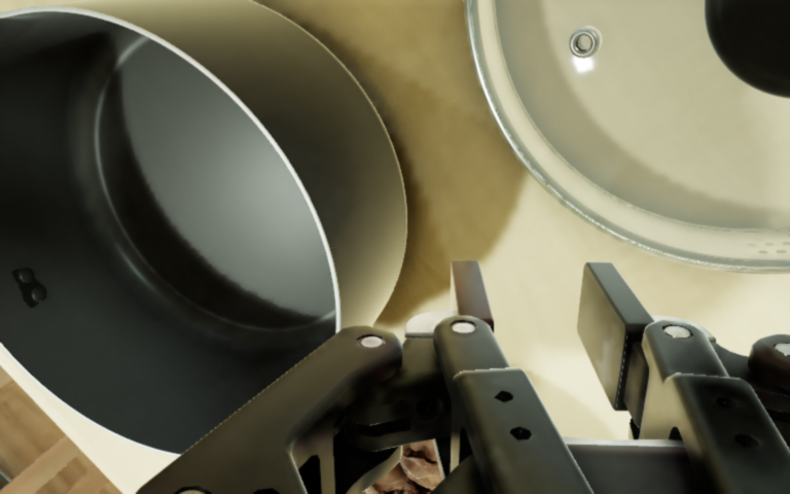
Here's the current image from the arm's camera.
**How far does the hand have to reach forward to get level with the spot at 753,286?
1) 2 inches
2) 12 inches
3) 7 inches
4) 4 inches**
4)

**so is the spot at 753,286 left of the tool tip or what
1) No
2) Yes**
1)

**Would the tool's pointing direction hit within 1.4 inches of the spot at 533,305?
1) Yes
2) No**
2)

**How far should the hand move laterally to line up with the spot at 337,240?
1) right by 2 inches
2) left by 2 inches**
2)

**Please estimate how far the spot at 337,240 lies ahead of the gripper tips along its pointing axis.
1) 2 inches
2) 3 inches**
1)

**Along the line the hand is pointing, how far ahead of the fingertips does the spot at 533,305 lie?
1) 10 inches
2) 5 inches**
2)

